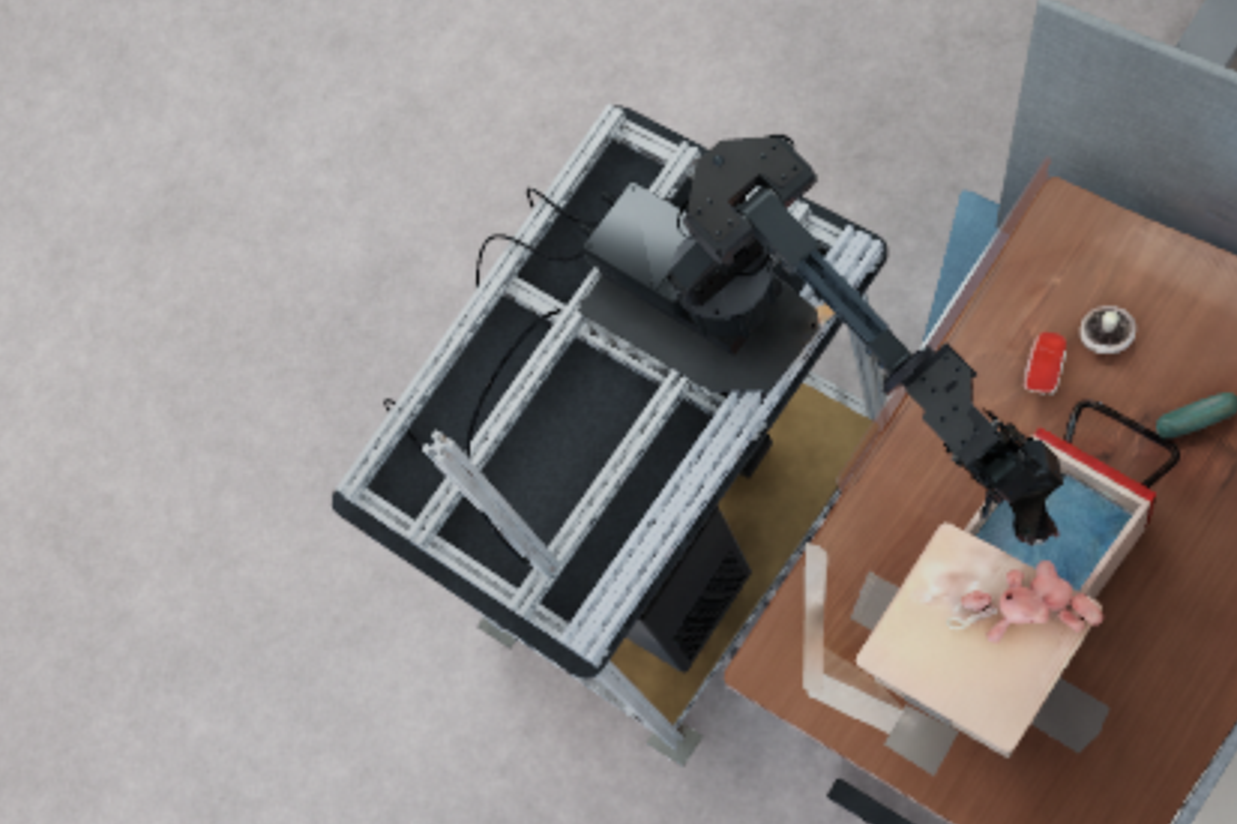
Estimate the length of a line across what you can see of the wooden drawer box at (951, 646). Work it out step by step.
True span ≈ 20.2 cm
Opposite edges: (857, 662), (1092, 623)
Span in the image = √((1092 − 857)² + (662 − 623)²) = 238 px
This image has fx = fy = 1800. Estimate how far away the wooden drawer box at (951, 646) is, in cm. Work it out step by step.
Depth = focal length × true span / span in the image = 1800 × 20.2 / 238 = 152.8 cm
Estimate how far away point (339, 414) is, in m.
2.750
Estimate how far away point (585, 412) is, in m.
1.890
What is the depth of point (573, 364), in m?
1.910
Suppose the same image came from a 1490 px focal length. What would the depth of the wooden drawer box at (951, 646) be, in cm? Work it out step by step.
Depth = focal length × true span / span in the image = 1490 × 20.2 / 238 = 126.5 cm
